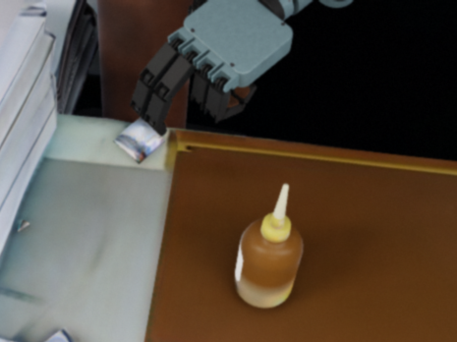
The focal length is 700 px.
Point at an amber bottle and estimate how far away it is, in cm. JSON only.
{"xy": [264, 286], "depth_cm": 77.2}
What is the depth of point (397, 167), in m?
0.955
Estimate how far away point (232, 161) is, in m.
0.950
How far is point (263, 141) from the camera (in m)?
0.975
